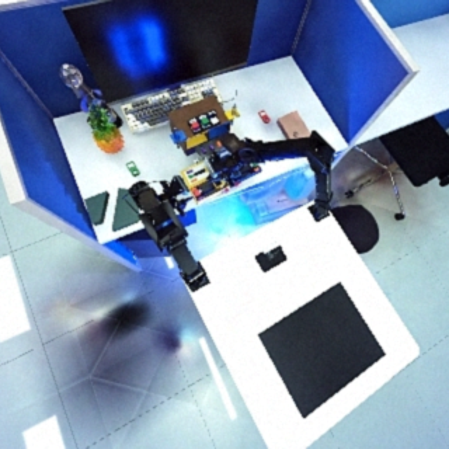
From where this photo was taken, how far away is the black rack, in centimetres? 113.0 centimetres
How wide is the black rectangular slab, in centimetres? 39.8 centimetres
